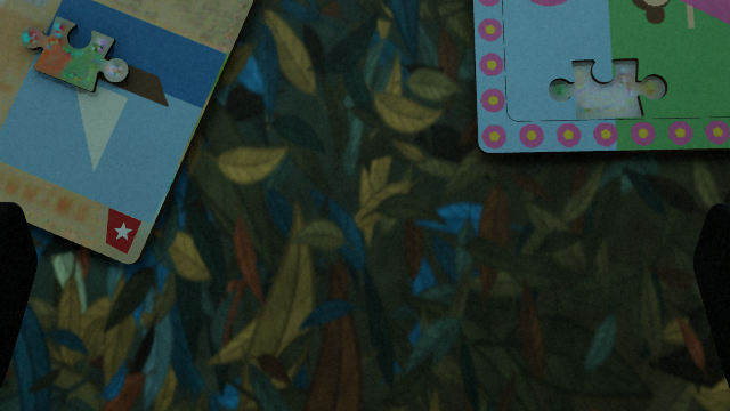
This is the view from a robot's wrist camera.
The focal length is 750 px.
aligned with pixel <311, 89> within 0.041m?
no
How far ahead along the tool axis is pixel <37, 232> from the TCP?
0.194m
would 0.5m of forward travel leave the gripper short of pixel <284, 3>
no
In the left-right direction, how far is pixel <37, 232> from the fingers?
0.149m left
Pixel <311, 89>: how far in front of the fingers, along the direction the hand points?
0.237m
